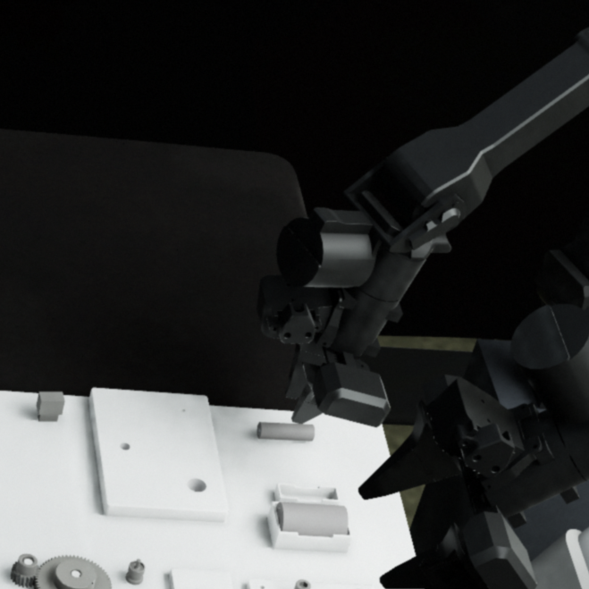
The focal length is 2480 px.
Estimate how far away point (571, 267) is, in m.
2.257
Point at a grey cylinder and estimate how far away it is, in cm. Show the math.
Location: (276, 433)
Edge pixels: (256, 430), (314, 432)
Size in the image = √((314 - 256)² + (432 - 430)²) = 58 px
True size ≈ 5.2 cm
Depth = focal length · true size / size in the image = 2480 · 5.2 / 58 = 222.3 cm
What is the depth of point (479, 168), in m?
2.046
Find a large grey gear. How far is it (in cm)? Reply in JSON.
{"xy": [60, 584], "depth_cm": 200.1}
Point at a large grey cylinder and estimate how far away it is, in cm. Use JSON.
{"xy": [305, 521], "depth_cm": 210.8}
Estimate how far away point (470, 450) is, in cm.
165.8
